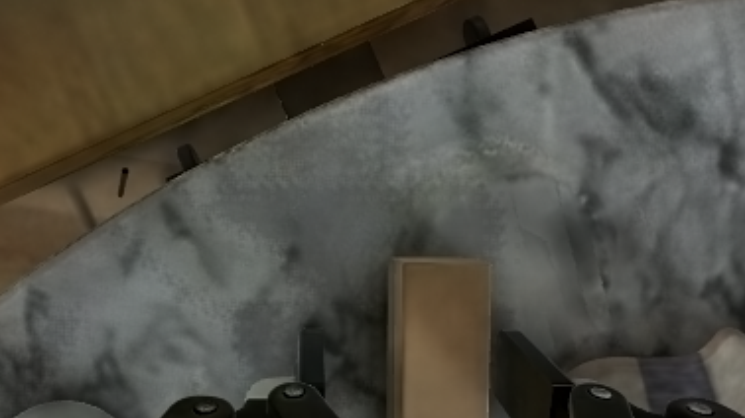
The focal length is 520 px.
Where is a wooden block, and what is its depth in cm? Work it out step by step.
Location: (452, 411)
Opposite edges: (394, 372), (488, 373)
Apparent span = √((488 − 394)² + (373 − 372)²) = 94 px
Actual span ≈ 2.6 cm
Distance = focal length × actual span ÷ apparent span = 520 × 2.6 ÷ 94 = 14.4 cm
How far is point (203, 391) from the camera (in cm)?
17.3
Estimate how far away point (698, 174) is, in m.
0.174
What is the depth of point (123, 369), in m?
0.172
